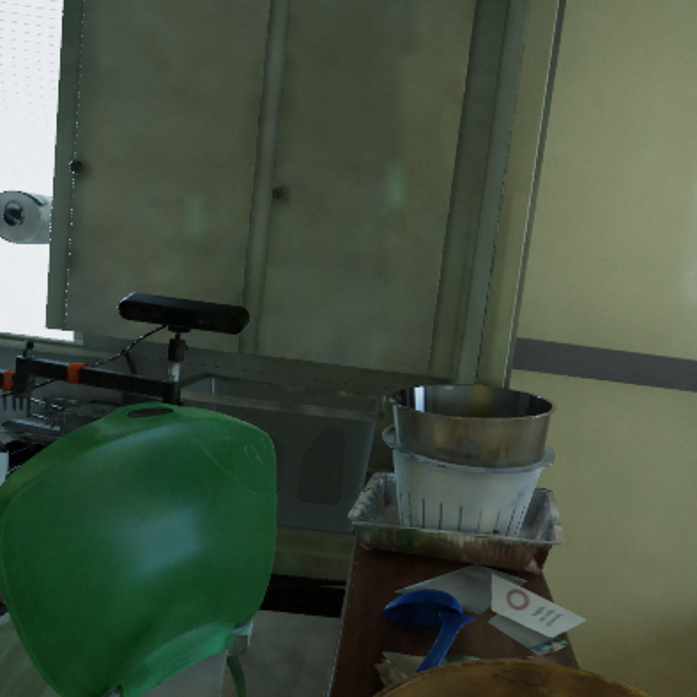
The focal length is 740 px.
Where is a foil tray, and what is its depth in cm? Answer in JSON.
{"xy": [545, 526], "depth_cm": 112.7}
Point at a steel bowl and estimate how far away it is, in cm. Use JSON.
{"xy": [457, 437], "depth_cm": 100.4}
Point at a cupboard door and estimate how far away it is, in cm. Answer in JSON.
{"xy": [361, 306], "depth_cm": 163.8}
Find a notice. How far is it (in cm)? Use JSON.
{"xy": [529, 620], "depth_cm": 89.4}
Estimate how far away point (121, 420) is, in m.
0.583
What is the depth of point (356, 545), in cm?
107.8
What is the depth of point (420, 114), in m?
1.579
